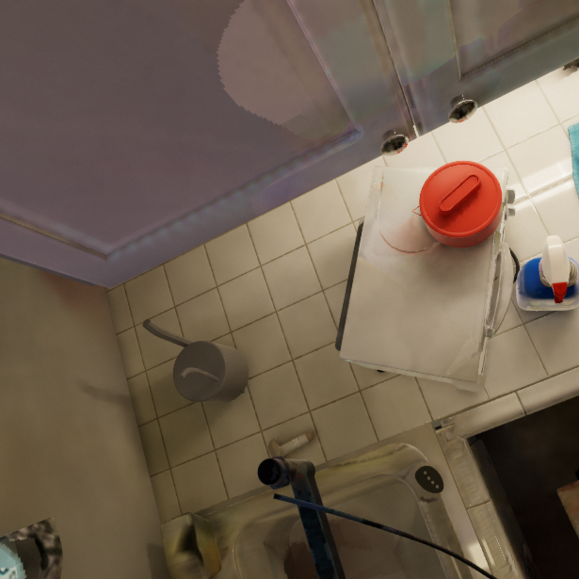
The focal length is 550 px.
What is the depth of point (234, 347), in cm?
117.8
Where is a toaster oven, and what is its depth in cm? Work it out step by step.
Position in the image: (396, 275)
Edges: (353, 252), (513, 284)
Apparent size = sqrt((513 - 353)^2 + (284 - 252)^2) = 163 px
True size: about 26.0 cm
Distance from the camera = focal length * true size / apparent size = 550 * 26.0 / 163 = 87.7 cm
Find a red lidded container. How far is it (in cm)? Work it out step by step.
Position in the image: (444, 206)
Edges: (418, 199), (501, 199)
Apparent size = 501 - 418 = 83 px
True size: about 12.2 cm
Distance from the camera = focal length * true size / apparent size = 550 * 12.2 / 83 = 80.8 cm
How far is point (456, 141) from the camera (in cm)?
112.3
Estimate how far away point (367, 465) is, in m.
1.038
